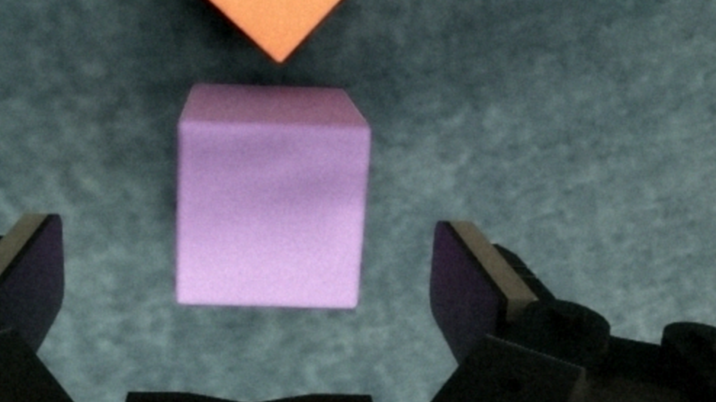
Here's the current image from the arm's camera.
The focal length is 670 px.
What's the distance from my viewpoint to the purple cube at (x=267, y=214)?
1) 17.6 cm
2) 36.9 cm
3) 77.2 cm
1
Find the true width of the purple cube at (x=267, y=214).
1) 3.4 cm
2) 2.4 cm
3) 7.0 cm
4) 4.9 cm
4
